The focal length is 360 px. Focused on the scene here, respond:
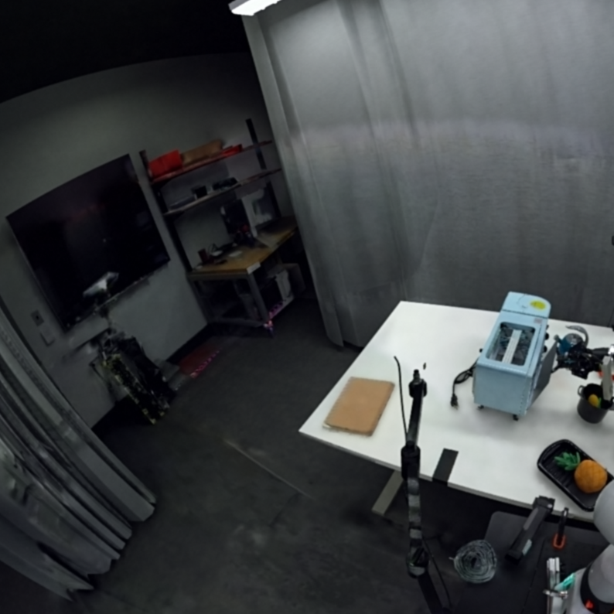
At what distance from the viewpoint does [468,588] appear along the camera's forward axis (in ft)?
1.910

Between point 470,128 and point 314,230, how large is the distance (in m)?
1.203

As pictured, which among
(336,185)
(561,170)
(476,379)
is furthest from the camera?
(336,185)

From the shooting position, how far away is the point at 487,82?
131.5 centimetres

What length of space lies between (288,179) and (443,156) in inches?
41.45

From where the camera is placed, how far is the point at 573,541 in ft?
1.832

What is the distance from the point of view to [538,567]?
54.6 cm

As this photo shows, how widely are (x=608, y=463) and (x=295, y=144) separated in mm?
2249

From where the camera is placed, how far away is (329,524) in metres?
1.580

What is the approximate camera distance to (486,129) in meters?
1.434

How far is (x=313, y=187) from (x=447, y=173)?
0.858 meters

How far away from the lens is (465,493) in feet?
4.924

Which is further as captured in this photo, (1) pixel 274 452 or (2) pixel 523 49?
(1) pixel 274 452

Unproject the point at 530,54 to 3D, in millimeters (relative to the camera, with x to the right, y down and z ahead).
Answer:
(991, -1180, 1120)

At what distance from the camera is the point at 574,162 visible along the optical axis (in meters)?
1.283

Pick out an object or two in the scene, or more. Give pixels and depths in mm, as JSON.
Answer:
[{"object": "brown cutting board", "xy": [357, 414], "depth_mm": 1197}, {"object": "light blue toaster oven", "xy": [526, 316], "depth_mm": 1084}, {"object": "orange toy", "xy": [587, 471], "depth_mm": 655}]

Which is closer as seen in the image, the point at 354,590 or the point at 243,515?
the point at 354,590

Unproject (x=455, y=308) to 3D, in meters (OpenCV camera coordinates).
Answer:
(0.707, 0.000, 1.608)
